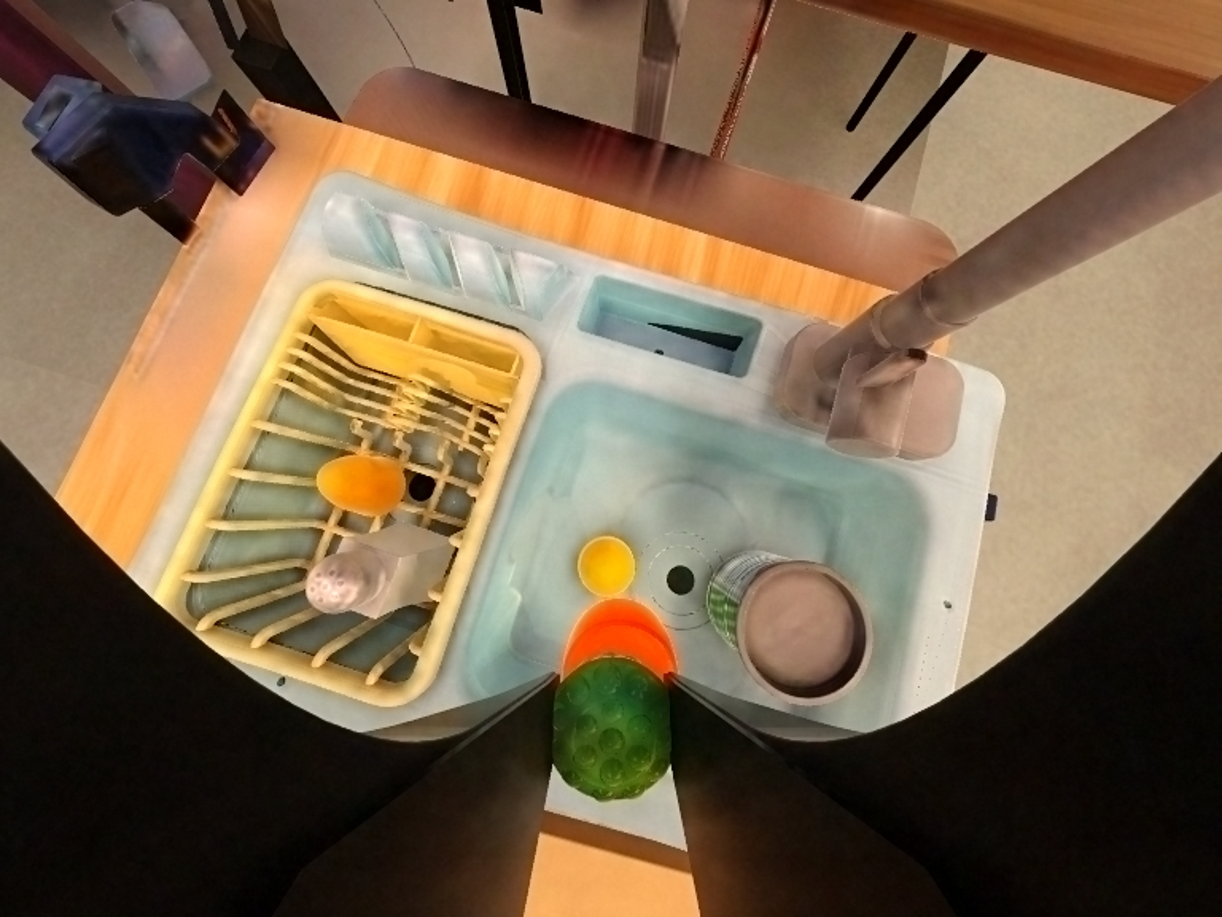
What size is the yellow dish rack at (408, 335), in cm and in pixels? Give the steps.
Physical size ≈ 18.4 cm
Opposite edges: (281, 674), (412, 299)
Size in the image = sqrt((412 - 281)^2 + (674 - 299)^2) = 397 px
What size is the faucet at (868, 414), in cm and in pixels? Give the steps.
Physical size ≈ 4.2 cm
Opposite edges: (856, 456), (888, 353)
Size in the image = sqrt((888 - 856)^2 + (456 - 353)^2) = 108 px
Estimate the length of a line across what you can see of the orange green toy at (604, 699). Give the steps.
Physical size ≈ 2.8 cm
Opposite edges: (555, 695), (669, 705)
Size in the image = sqrt((669 - 555)^2 + (705 - 695)^2) = 114 px
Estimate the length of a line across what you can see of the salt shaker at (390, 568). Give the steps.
Physical size ≈ 7.6 cm
Opposite edges: (305, 593), (453, 551)
Size in the image = sqrt((453 - 305)^2 + (593 - 551)^2) = 154 px
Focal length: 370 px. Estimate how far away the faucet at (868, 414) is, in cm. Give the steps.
Depth = focal length * physical size / size in the image = 370 * 4.2 / 108 = 14.4 cm
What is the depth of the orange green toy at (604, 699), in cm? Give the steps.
Depth = focal length * physical size / size in the image = 370 * 2.8 / 114 = 9.1 cm
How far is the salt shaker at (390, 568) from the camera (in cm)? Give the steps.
Depth = focal length * physical size / size in the image = 370 * 7.6 / 154 = 18.3 cm
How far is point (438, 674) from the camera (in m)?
0.171
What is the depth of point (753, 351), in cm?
19.6
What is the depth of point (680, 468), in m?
0.241
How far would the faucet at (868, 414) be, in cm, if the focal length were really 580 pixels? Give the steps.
Depth = focal length * physical size / size in the image = 580 * 4.2 / 108 = 22.6 cm
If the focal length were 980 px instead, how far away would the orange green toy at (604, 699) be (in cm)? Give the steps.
Depth = focal length * physical size / size in the image = 980 * 2.8 / 114 = 24.1 cm
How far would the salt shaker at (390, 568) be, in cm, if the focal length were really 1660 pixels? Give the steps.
Depth = focal length * physical size / size in the image = 1660 * 7.6 / 154 = 81.9 cm
